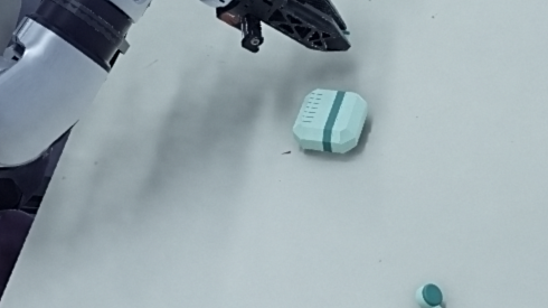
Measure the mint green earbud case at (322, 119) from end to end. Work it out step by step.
Physical size: about 4.7 cm
Edge pixels: (297, 116), (363, 124)
Size in pixels = sqrt((363 - 297)^2 + (124 - 116)^2) = 66 px
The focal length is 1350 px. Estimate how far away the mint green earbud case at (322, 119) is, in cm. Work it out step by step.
Distance = focal length * physical size / size in pixels = 1350 * 4.7 / 66 = 96.1 cm
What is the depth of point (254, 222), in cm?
92.1
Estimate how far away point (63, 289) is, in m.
0.902
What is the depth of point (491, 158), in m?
0.930
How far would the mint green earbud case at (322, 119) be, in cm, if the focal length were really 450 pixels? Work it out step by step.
Distance = focal length * physical size / size in pixels = 450 * 4.7 / 66 = 32.0 cm
